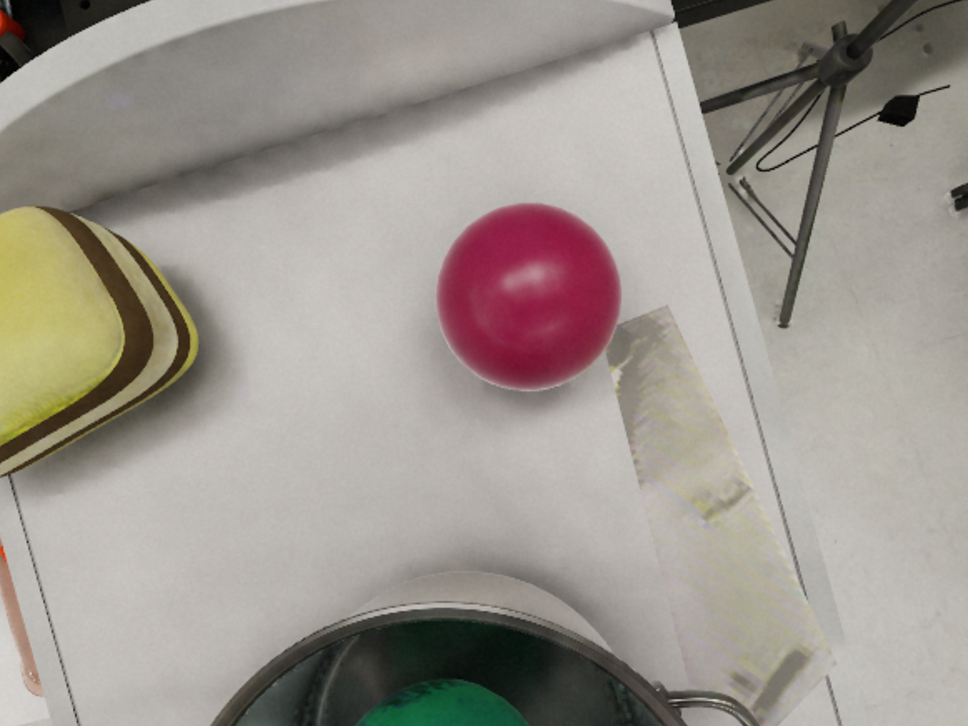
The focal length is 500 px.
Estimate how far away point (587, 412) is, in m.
0.160
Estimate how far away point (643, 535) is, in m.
0.158
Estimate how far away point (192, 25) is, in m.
0.115
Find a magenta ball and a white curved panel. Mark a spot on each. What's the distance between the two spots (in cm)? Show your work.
Magenta ball: pixel (533, 310), depth ≈ 11.2 cm
White curved panel: pixel (134, 84), depth ≈ 12.5 cm
Gap in the image plane ≈ 11.5 cm
Depth gap = 12.5 - 11.2 = 1.3 cm
Total distance = √(gap in the image plane² + depth gap²) = √(11.5² + 1.3²) = 11.6 cm
